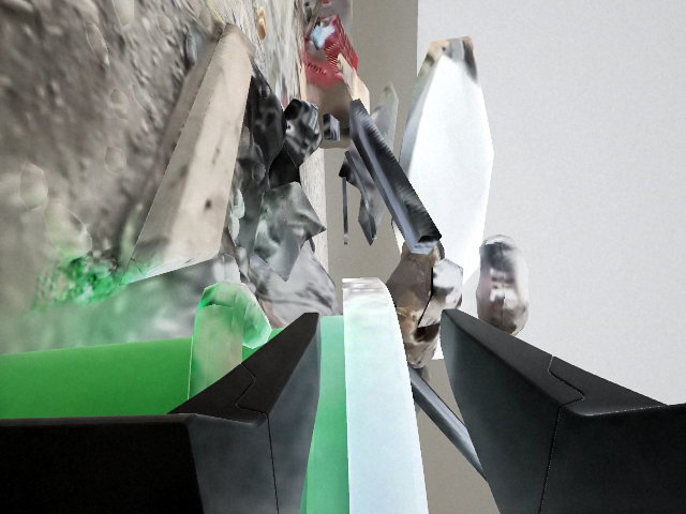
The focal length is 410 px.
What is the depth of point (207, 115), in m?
0.459
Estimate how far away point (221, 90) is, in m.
0.498
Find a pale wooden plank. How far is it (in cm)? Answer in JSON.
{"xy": [196, 169], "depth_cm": 41.6}
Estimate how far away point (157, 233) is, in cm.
35.5
